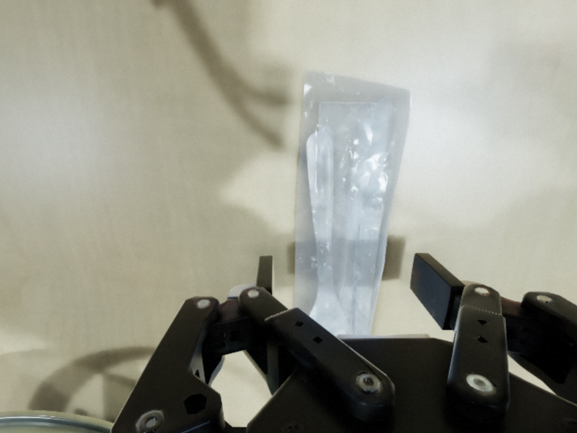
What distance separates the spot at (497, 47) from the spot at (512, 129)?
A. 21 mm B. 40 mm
B

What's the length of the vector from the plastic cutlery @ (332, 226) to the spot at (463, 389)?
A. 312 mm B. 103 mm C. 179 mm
B

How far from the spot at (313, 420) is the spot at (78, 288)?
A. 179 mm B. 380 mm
A

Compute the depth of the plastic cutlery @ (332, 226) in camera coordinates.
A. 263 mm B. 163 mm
B

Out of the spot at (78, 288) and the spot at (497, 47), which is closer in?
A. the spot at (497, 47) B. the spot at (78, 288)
A

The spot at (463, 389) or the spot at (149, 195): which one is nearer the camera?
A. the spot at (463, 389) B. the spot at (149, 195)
A

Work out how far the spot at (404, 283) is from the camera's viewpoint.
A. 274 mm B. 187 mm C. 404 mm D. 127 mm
B

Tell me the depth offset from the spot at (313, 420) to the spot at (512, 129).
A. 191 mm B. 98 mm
B

